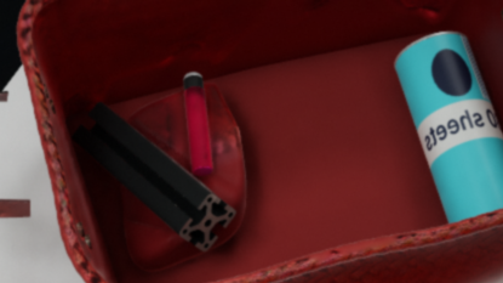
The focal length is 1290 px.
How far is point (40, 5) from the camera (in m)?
0.958
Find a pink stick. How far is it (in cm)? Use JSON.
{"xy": [199, 125], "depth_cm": 101.4}
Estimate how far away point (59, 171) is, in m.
0.901
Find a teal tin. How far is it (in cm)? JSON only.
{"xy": [452, 68], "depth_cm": 102.6}
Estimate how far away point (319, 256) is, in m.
0.868
